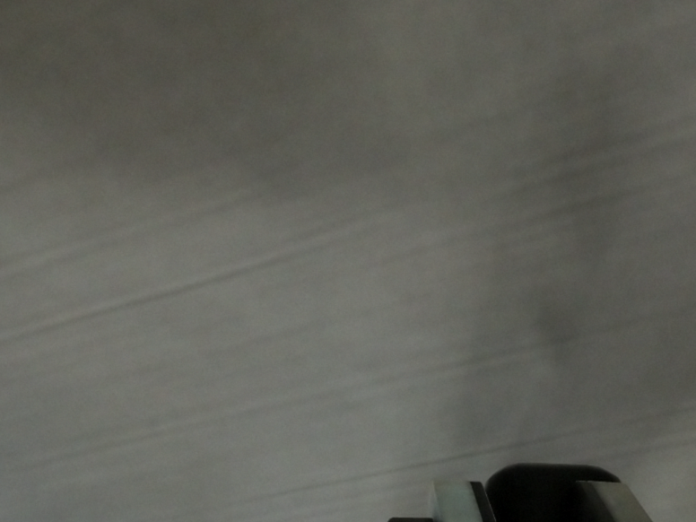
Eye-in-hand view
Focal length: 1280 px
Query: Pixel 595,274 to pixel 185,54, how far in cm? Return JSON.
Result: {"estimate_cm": 6.6}
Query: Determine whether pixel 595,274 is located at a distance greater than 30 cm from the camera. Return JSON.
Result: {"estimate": false}
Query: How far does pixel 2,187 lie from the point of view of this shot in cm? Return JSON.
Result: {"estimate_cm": 18.1}
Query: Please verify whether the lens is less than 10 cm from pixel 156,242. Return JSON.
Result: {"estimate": false}
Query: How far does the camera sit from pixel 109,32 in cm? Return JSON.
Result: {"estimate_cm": 15.7}
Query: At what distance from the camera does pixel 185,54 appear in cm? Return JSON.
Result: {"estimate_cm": 15.8}
